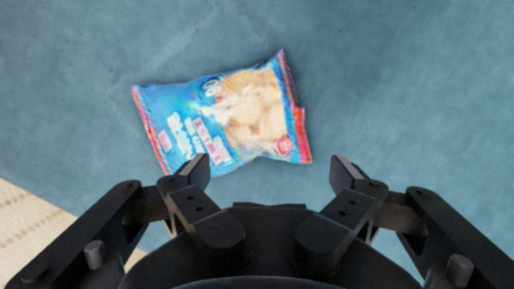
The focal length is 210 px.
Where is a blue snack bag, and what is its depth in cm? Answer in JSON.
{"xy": [199, 117], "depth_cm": 20.8}
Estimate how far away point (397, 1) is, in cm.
20.6
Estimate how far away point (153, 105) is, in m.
0.226
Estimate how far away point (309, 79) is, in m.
0.231
